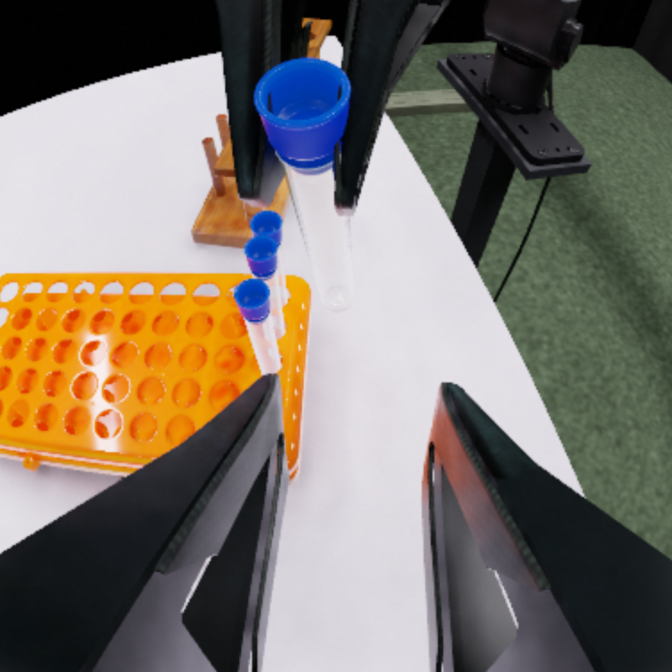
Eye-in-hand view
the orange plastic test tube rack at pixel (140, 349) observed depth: 0.28 metres
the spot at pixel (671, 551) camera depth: 0.75 metres
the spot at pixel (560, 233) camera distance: 1.14 metres
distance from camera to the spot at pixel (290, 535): 0.27 metres
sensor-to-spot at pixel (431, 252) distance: 0.37 metres
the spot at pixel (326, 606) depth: 0.25 metres
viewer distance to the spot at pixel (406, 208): 0.40 metres
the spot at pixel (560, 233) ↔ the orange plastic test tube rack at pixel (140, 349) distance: 1.13 metres
